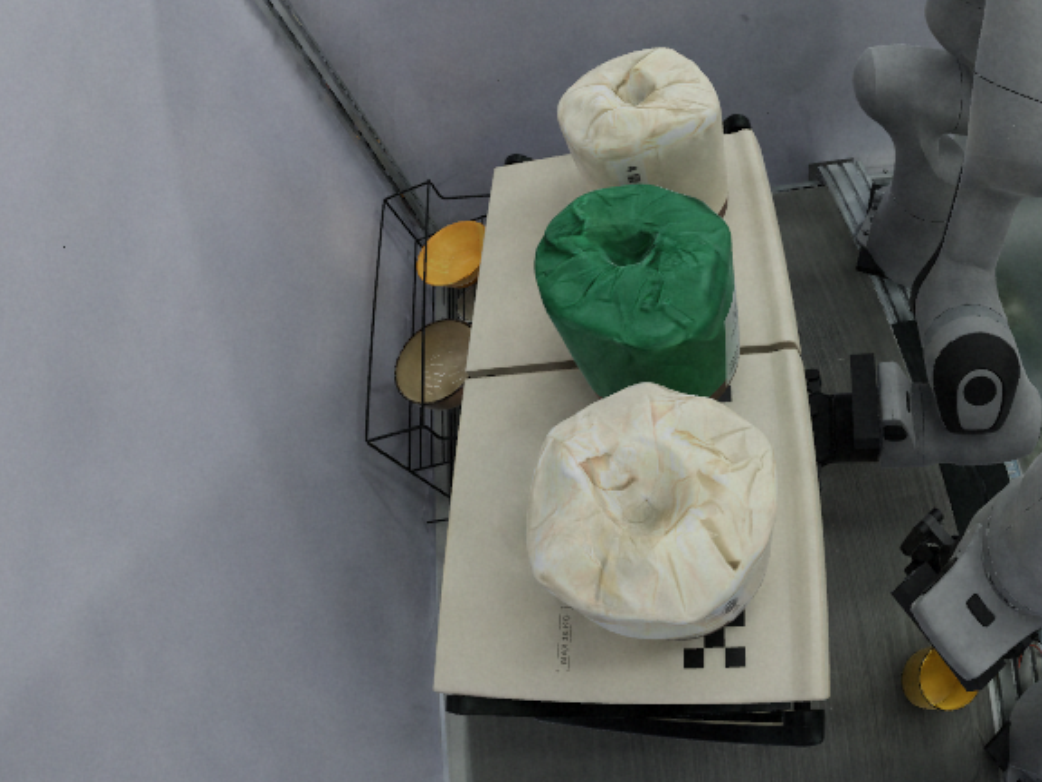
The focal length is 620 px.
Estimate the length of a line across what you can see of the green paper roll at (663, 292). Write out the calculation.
True size ≈ 10.9 cm
Edge pixels: (539, 292), (735, 292)
Size in the image = 735 - 539 = 196 px
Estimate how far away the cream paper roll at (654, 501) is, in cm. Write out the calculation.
True size ≈ 11.5 cm
Edge pixels: (621, 635), (682, 393)
Size in the image = sqrt((682 - 621)^2 + (635 - 393)^2) = 250 px
Depth = focal length * true size / size in the image = 620 * 11.5 / 250 = 28.5 cm
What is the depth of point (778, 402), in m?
0.386
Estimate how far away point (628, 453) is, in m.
0.277
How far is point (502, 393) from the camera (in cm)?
44.8
